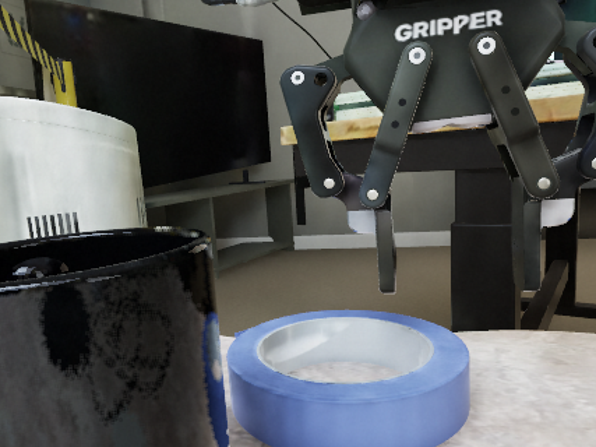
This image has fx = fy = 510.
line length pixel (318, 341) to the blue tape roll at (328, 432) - 0.091 meters.
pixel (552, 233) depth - 1.722 meters.
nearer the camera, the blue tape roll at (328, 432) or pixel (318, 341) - The blue tape roll at (328, 432).
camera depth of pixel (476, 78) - 0.214 meters.
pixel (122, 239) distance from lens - 0.164 meters.
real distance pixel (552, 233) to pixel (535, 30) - 1.677 meters.
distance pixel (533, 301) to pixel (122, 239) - 1.323 meters.
